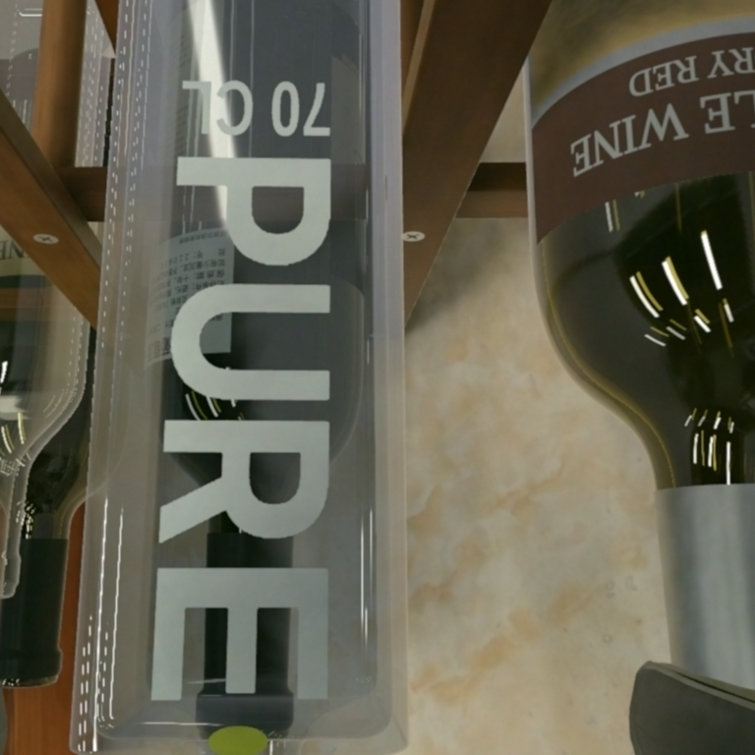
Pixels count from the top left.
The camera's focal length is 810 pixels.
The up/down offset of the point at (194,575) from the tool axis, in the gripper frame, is 1.4 centimeters down.
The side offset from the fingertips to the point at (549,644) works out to 7.1 centimeters right.
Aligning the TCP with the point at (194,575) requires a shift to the left.
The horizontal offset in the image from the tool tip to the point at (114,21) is 9.0 centimeters left.
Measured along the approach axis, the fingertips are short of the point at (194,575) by 2.8 centimeters.
